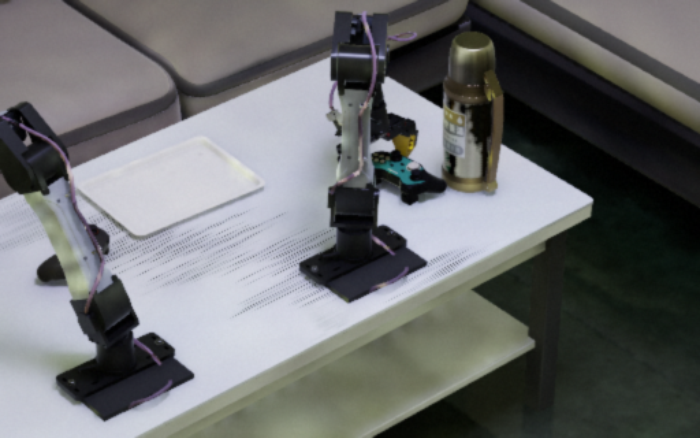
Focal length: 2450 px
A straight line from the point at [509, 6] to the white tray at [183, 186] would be 1.16 m long.
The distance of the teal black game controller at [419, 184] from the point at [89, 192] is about 0.60 m.
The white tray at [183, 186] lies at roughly 4.49 m from the camera.
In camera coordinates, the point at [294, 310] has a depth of 4.19 m.
